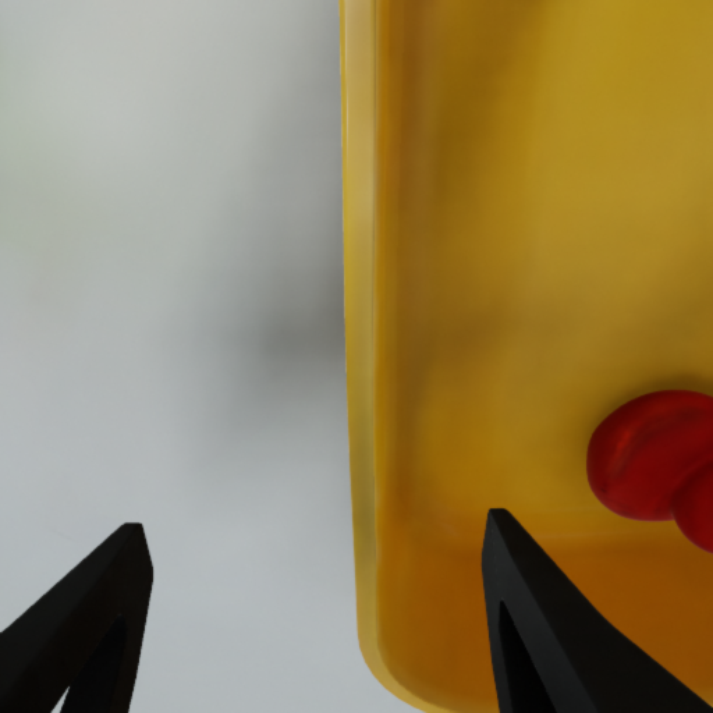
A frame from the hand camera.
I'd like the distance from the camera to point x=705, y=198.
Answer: 17.6 cm.
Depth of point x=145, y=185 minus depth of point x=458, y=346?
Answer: -2.8 cm.
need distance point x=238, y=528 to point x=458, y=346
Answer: 10.3 cm.
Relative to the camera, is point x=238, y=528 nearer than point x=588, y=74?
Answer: Nope.
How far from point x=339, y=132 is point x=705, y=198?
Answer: 9.7 cm.
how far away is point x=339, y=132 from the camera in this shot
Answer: 16.4 cm.
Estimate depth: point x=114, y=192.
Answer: 16.8 cm.
